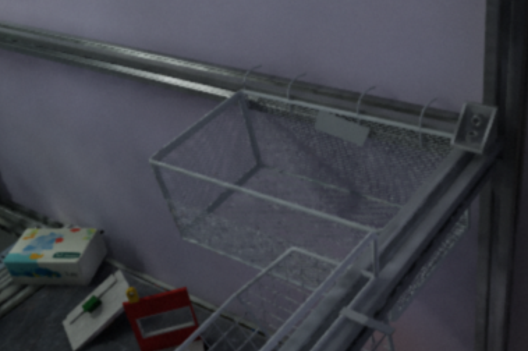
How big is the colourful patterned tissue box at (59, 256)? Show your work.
Real size ~ 15.6 cm
Endpoints: (5, 256), (104, 256)
Apparent size = 104 - 5 = 99 px
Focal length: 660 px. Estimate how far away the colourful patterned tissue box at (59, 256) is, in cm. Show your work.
Depth = focal length * real size / apparent size = 660 * 15.6 / 99 = 104.0 cm
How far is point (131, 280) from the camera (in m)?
1.080
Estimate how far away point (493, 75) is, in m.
0.513
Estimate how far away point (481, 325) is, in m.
0.685
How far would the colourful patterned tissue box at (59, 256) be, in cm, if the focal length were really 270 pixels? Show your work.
Depth = focal length * real size / apparent size = 270 * 15.6 / 99 = 42.5 cm
